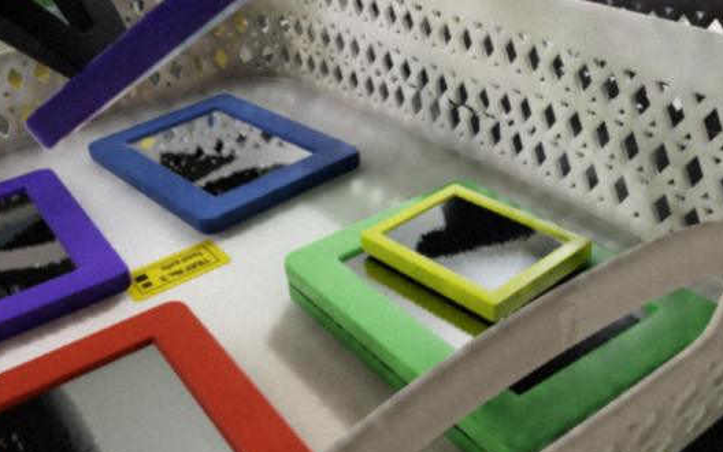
| depth diff the blue mirror near (237, 140) - the small yellow mirror near (490, 254) (cm) | 12.3 |
| true distance the large purple mirror near (214, 4) to pixel (254, 333) (cm) | 12.9 |
| spatial distance the small yellow mirror near (490, 254) to the blue mirror near (237, 140) (cm) | 15.8 |
| range to the large purple mirror near (214, 4) (cm) | 12.7 |
| distance camera to pixel (557, 408) (cm) | 17.6 |
| pixel (673, 45) depth estimate (cm) | 23.0 |
